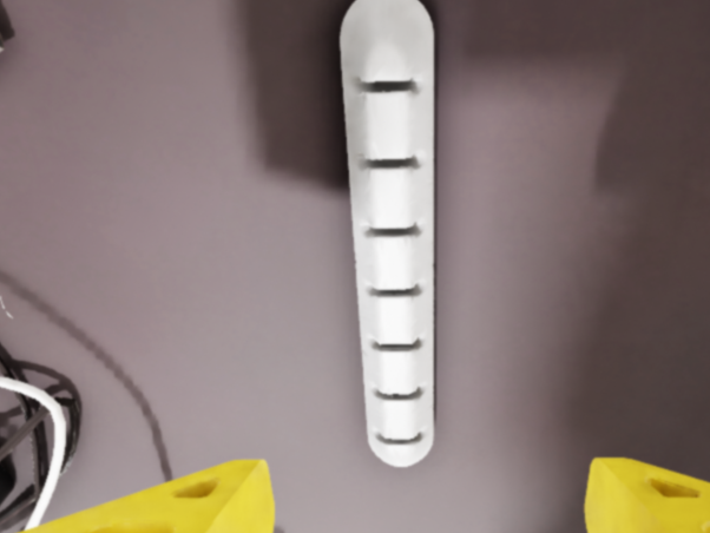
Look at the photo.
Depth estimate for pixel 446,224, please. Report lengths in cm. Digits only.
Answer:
13.2
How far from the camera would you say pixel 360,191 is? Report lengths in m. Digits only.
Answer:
0.119
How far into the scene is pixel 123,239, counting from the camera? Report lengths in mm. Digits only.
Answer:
143
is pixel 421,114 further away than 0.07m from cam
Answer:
yes
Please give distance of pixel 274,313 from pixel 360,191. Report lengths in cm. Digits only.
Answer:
4.7
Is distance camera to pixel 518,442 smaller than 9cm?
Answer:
no
